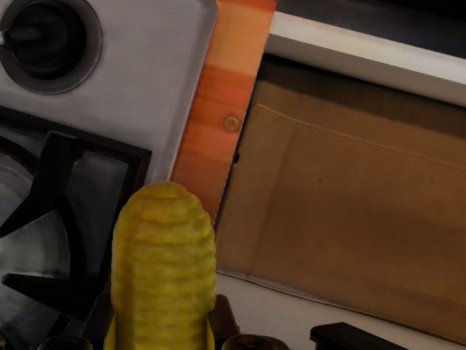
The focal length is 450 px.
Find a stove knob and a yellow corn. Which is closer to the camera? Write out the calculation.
Stove knob: at (48, 37), depth ≈ 18.9 cm
Yellow corn: at (150, 237), depth ≈ 11.7 cm
Depths: 11.7 < 18.9
Closer to the camera: yellow corn
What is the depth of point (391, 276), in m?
0.295
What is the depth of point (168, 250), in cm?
11.6
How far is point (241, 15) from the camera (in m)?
0.208
